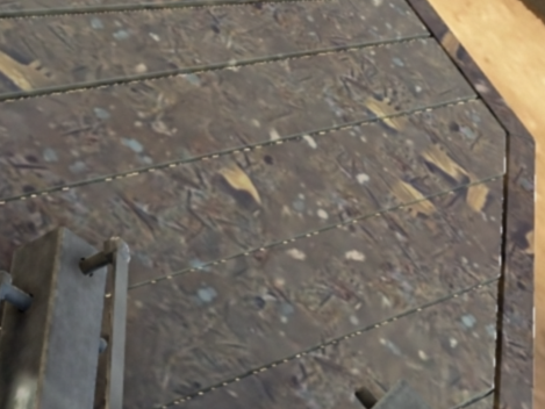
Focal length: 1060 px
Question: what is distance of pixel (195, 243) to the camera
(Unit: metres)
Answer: approximately 0.595m

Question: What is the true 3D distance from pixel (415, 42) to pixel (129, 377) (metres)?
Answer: approximately 0.427m

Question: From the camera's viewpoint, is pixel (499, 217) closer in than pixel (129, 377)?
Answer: no

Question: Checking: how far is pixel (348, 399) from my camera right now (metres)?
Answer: approximately 0.579m

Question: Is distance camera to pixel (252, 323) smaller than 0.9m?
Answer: yes

